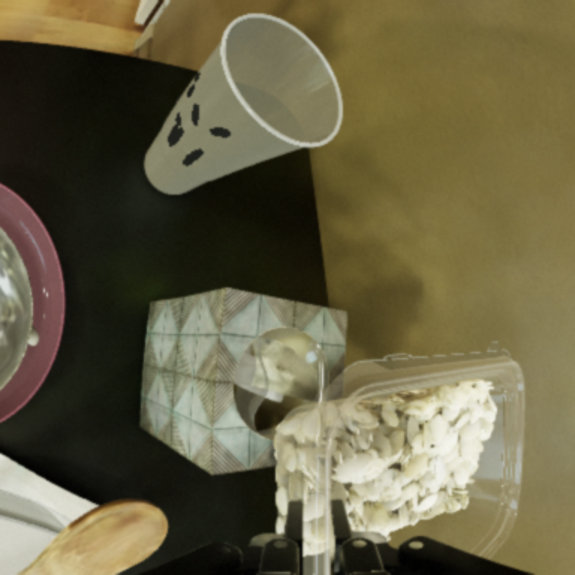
Input: From the hand camera, give the translucent cup located at (285, 104)'s vertical offset from the gripper centerline.
Output: up 26.2 cm
Input: How far to the left or right of where the gripper is pointing is the wooden spoon located at (90, 545)?
Output: left 13.1 cm
Input: Compared with the jaws, is the translucent cup located at (285, 104) on the left or the right?
Output: left
Input: The wooden spoon located at (90, 545) — how far ahead of the fingertips along the approach axis?
Output: about 1.4 cm
Input: how far till the fingertips are even with the translucent cup located at (285, 104)
Output: about 8.4 cm
Input: In the robot's wrist image, does the tool tip move up or down to aim at the wooden spoon located at (90, 545)?
Output: down
